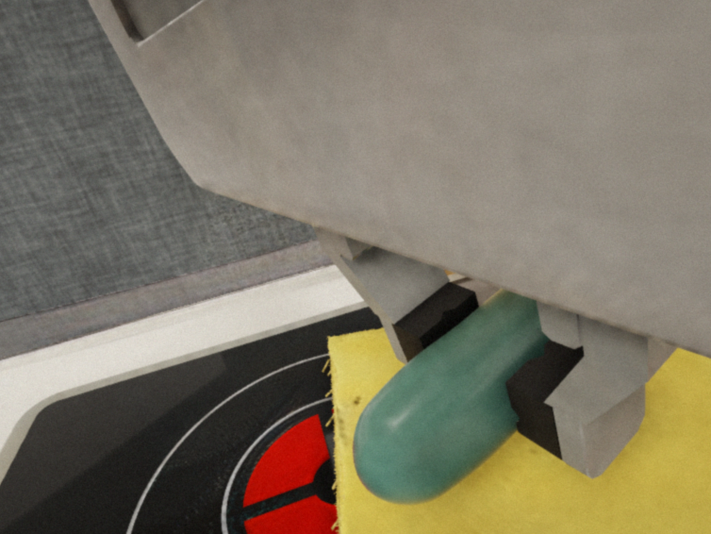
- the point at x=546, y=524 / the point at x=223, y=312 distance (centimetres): 16
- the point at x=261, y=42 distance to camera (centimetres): 6
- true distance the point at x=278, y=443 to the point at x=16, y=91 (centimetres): 23
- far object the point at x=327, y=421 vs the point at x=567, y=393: point at x=327, y=421
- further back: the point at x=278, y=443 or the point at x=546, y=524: point at x=278, y=443
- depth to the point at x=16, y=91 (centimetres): 25
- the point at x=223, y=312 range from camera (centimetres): 22
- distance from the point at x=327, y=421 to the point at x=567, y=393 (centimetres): 8
